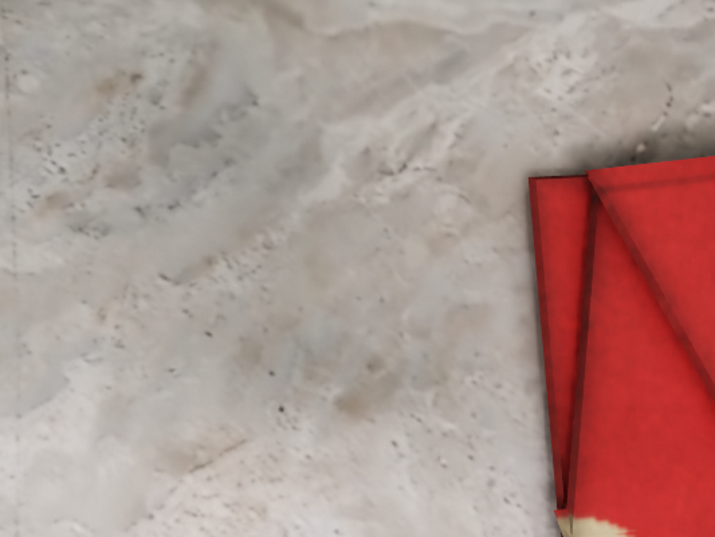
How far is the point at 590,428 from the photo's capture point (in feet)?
0.509

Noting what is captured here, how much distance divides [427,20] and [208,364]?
0.103 m

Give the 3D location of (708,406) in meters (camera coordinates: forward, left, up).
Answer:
(0.154, -0.080, -0.031)

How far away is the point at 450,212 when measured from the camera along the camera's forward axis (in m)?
0.169

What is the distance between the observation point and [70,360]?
15.9cm

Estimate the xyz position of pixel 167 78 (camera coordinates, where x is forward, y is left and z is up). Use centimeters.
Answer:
(16.9, 4.8, 4.8)

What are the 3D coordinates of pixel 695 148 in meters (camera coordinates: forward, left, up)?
(0.175, -0.087, 0.031)

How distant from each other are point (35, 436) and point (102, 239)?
0.160ft

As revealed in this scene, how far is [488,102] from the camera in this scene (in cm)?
17.3

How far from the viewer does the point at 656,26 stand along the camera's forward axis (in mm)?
178

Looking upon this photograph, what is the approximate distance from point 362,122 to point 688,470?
112mm

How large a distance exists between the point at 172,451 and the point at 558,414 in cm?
9.2

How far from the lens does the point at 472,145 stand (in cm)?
17.1

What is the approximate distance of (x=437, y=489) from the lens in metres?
0.161

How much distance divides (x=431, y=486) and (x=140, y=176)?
0.103 meters

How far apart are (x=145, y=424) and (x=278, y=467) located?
3.3 cm

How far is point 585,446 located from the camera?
0.507 ft

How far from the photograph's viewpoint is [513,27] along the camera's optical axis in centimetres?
17.6
